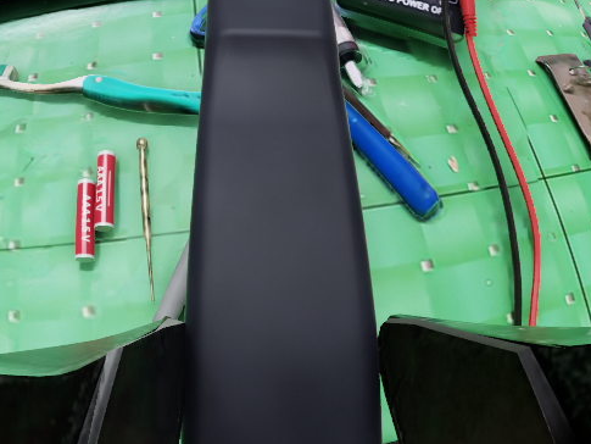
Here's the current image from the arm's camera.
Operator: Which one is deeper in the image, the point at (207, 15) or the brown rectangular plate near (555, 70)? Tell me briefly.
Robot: The brown rectangular plate near (555, 70) is deeper.
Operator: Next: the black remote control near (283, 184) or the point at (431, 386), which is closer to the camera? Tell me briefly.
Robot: The point at (431, 386), it seems.
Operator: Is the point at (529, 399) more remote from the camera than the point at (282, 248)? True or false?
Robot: False
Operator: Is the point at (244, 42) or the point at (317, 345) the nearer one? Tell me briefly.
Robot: That would be the point at (317, 345).
